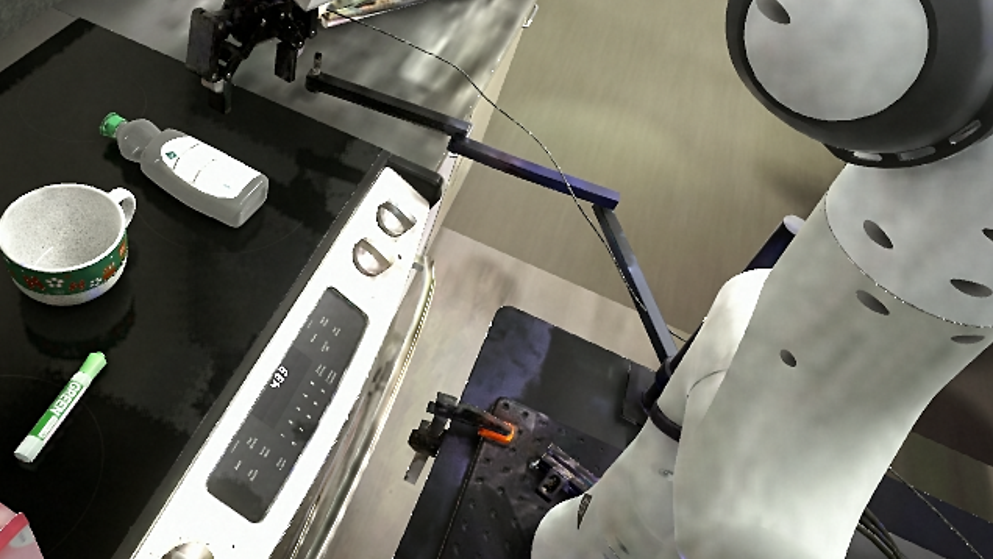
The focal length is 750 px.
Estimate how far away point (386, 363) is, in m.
1.939
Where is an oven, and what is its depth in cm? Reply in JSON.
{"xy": [367, 441], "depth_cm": 98.8}
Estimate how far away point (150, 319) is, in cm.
85.2
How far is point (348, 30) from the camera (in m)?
1.316
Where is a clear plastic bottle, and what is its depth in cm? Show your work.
Pixel: (172, 160)
Opposite edges: (115, 134), (259, 206)
Size in the image = √((259 − 115)² + (206 − 134)²) = 161 px
Actual size ≈ 20.4 cm
Distance from the camera = focal length × actual size / size in the image = 750 × 20.4 / 161 = 95.0 cm
